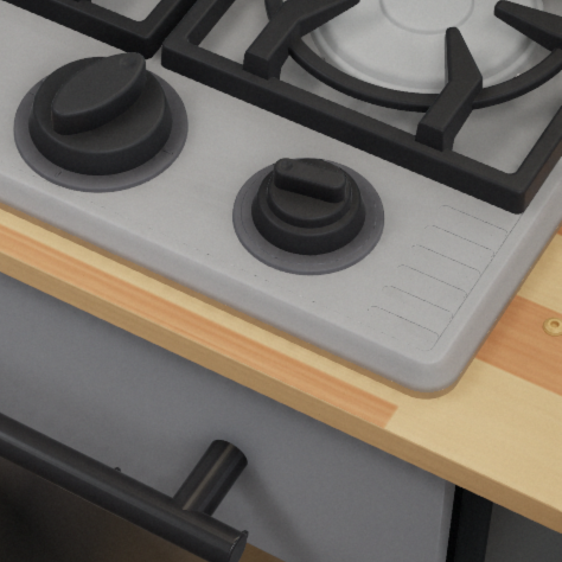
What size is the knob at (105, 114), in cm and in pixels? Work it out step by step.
Actual span ≈ 4.8 cm
Edges: (28, 126), (170, 105)
Apparent span = √((170 − 28)² + (126 − 105)²) = 144 px
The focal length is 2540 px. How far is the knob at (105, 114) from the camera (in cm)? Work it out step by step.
Distance from the camera = focal length × actual span ÷ apparent span = 2540 × 4.8 ÷ 144 = 84.7 cm
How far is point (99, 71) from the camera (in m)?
0.838
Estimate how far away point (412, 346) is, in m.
0.781
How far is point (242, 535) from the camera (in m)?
0.821
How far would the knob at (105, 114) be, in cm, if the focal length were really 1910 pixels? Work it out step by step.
Distance from the camera = focal length × actual span ÷ apparent span = 1910 × 4.8 ÷ 144 = 63.7 cm
